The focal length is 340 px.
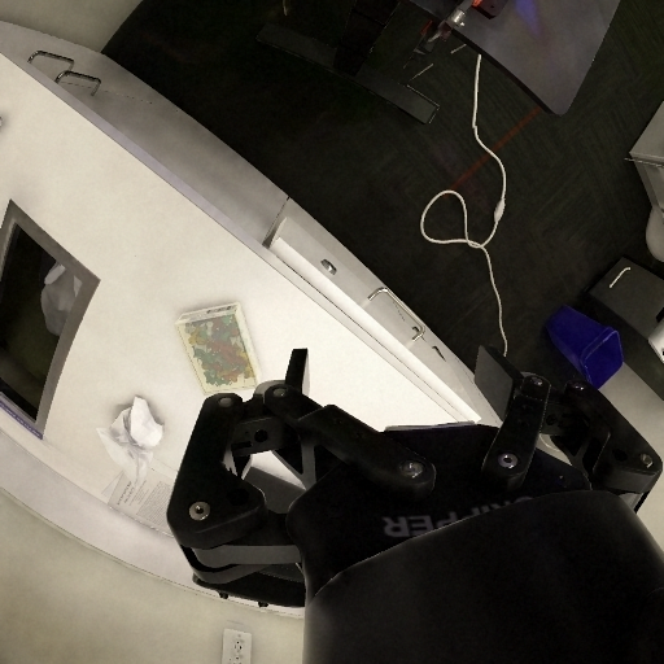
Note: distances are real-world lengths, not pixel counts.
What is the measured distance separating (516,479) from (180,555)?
2.428 feet

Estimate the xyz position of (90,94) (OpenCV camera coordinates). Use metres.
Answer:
(-0.380, -0.374, 0.340)

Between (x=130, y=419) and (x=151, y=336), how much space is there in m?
0.114

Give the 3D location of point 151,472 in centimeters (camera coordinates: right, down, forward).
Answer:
(-28.9, 22.5, 45.5)

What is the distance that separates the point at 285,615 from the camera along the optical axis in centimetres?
60.9

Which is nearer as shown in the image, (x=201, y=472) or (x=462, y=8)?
(x=201, y=472)

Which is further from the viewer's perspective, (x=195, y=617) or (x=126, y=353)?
(x=195, y=617)

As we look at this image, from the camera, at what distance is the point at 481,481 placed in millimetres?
75

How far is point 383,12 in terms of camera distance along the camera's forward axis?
0.396 m

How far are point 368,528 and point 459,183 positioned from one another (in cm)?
125.8

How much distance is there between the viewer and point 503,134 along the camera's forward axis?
0.990 metres

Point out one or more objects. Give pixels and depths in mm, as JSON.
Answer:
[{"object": "crumpled white paper", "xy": [126, 440], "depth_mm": 357}, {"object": "blue recycling bin", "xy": [594, 341], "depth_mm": 1048}]

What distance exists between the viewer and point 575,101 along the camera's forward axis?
901 mm

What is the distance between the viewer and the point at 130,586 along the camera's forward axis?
0.437m

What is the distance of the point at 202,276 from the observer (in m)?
0.315

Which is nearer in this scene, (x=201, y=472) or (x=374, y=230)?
(x=201, y=472)

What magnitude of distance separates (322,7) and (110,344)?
1184mm

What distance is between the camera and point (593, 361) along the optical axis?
1.219 metres
